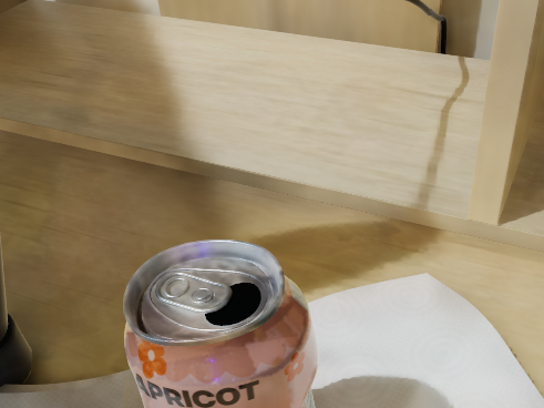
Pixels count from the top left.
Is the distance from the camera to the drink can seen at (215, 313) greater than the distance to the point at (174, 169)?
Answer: nope
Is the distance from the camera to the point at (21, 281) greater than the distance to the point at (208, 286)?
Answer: yep
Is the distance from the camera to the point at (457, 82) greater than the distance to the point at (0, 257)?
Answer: yep
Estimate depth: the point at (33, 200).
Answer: roughly 19.0 inches
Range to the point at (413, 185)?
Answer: roughly 17.3 inches
